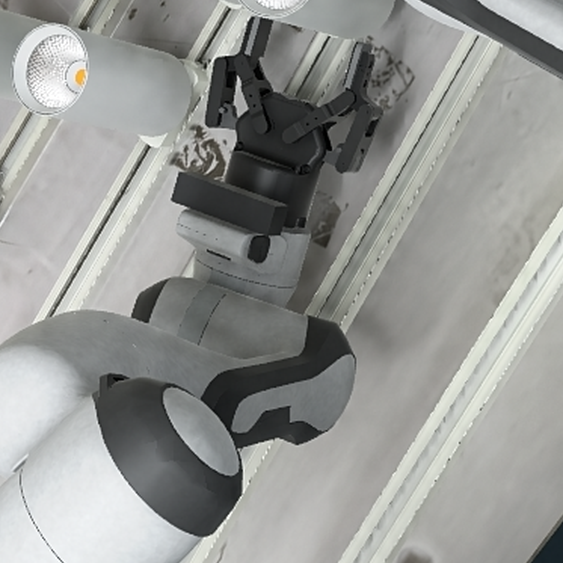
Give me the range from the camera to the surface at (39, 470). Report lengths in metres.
1.32 m
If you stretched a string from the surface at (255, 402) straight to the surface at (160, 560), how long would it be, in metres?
0.27 m
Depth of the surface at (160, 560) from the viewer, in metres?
1.31 m
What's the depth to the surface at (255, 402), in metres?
1.56 m
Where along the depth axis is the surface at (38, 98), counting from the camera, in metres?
1.78 m
